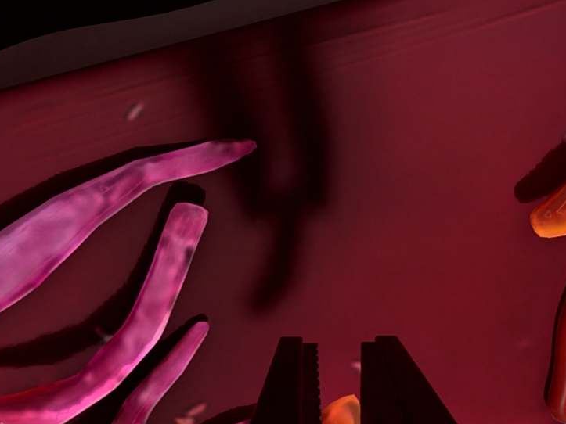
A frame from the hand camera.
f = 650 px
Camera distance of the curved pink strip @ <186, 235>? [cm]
about 16.8 cm
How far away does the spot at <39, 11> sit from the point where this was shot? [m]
about 0.826 m
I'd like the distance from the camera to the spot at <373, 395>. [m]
about 0.108 m
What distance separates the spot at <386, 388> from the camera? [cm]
about 10.6 cm
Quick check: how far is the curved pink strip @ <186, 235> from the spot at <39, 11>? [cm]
about 76.3 cm
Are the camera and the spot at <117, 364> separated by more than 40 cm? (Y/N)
N
